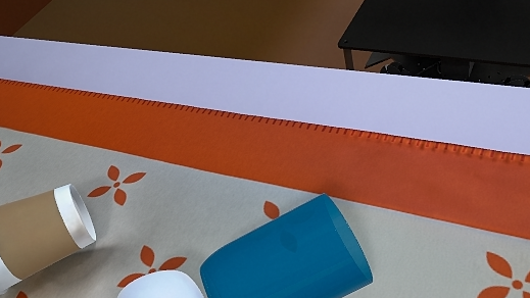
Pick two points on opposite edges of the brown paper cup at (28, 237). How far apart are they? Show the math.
Physical size ≈ 6.0 cm
Opposite edges: (11, 202), (44, 268)
Apparent size = √((44 − 11)² + (268 − 202)²) = 74 px
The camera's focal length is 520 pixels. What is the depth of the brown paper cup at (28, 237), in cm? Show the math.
Distance from the camera = focal length × physical size ÷ apparent size = 520 × 6.0 ÷ 74 = 42.2 cm
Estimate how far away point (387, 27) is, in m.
1.277
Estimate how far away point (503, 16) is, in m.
1.201
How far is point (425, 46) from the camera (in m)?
1.195
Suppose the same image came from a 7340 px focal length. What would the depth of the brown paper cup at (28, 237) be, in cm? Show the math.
Distance from the camera = focal length × physical size ÷ apparent size = 7340 × 6.0 ÷ 74 = 595.1 cm
